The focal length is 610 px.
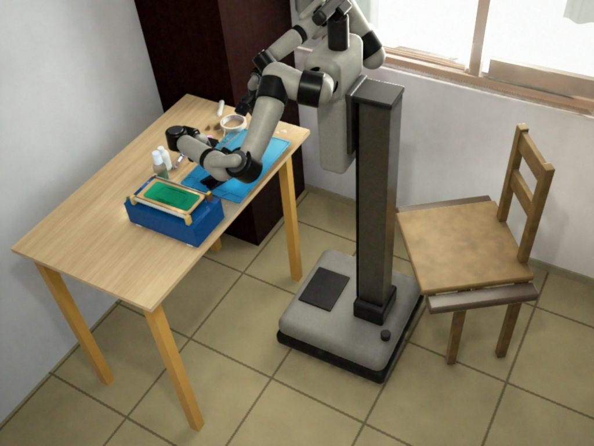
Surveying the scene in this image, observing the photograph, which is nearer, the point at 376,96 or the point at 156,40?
the point at 376,96

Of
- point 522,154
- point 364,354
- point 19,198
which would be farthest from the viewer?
point 364,354

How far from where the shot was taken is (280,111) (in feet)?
5.502

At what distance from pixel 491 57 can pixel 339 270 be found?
105.5cm

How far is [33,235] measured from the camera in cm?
201.0

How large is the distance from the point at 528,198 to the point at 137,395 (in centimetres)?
169.9

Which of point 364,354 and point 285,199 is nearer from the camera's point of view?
point 364,354

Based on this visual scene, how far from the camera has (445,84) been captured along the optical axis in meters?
2.474

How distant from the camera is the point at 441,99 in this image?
252.7 centimetres

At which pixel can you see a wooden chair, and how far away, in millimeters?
(429, 234), 2302 millimeters

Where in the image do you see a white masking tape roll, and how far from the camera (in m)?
(239, 128), 2.322 m

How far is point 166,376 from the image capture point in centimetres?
257.6

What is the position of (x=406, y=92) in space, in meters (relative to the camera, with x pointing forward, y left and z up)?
(2.594, -0.462, 0.553)

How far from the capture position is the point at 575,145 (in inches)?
92.75

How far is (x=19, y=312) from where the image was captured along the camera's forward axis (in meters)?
2.376

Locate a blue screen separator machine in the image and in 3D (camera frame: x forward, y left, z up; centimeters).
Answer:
[167, 201], at (190.3, 40.0, 6.7)

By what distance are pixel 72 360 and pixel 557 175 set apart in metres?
2.181

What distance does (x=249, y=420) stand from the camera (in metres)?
2.409

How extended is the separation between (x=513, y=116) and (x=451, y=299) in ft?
2.659

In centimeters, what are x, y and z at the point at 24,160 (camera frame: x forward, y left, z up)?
(217.1, 96.4, 22.1)
